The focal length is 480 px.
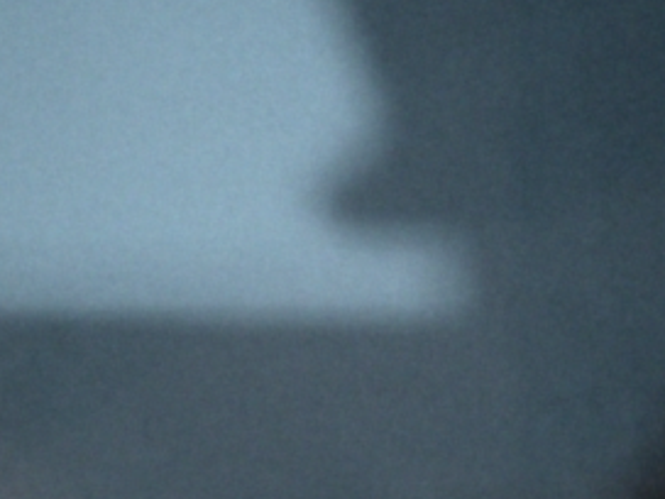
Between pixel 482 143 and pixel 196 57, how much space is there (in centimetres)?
1.2

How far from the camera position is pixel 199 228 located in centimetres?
2.2

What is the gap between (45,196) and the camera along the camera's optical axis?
0.020 metres

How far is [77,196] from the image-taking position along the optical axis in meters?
0.020

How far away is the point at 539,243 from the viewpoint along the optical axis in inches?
0.95

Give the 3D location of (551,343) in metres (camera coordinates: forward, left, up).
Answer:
(0.027, -0.012, -0.006)

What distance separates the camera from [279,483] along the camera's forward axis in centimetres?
3.1

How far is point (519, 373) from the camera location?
1.11 inches

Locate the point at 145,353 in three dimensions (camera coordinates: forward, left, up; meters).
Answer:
(0.025, 0.010, -0.006)

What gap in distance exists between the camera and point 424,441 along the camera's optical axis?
0.030 metres

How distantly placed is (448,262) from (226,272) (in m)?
0.011

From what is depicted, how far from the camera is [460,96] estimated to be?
0.067 feet

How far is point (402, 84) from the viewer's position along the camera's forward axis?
0.020 metres

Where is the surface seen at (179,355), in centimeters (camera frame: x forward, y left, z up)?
(2.5, 0.8, -0.6)

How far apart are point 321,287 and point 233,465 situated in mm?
15
